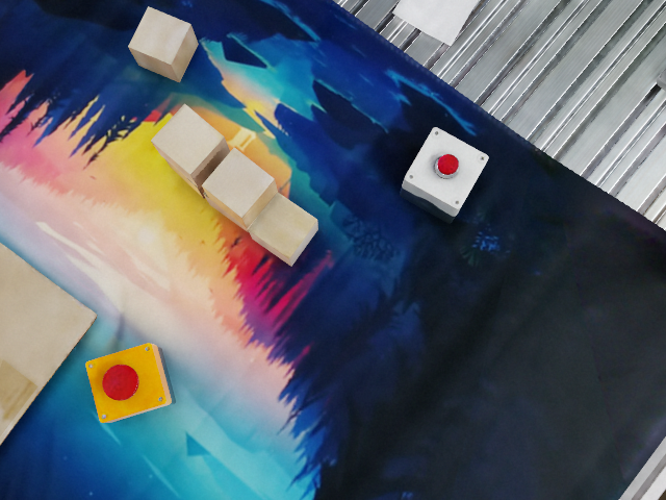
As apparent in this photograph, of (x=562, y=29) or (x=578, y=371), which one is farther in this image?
(x=562, y=29)

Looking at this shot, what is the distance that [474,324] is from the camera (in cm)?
105.9

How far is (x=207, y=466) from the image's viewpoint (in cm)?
103.0

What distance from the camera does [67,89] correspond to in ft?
3.651

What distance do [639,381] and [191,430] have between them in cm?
53.2

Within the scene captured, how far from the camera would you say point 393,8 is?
3.742 feet

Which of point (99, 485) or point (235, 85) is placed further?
point (235, 85)

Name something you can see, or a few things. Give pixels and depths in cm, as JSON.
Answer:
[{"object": "white button box", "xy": [457, 175], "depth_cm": 100.6}, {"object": "orange button box", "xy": [131, 371], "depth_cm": 96.4}, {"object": "wooden block", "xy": [174, 48], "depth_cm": 105.7}]

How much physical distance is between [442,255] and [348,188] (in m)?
0.143

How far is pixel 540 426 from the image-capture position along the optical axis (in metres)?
1.037

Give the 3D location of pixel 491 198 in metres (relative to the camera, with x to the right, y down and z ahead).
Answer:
(0.195, -0.063, 1.086)

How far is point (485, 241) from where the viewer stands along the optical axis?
1076 millimetres

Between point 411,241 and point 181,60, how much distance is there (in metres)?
0.360

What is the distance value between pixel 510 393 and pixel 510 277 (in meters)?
0.138

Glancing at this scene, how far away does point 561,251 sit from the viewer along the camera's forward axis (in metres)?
1.074

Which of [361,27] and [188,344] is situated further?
[361,27]

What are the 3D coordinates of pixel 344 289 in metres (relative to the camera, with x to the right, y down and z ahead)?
(0.014, 0.047, 1.067)

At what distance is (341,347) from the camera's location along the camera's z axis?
105.4 centimetres
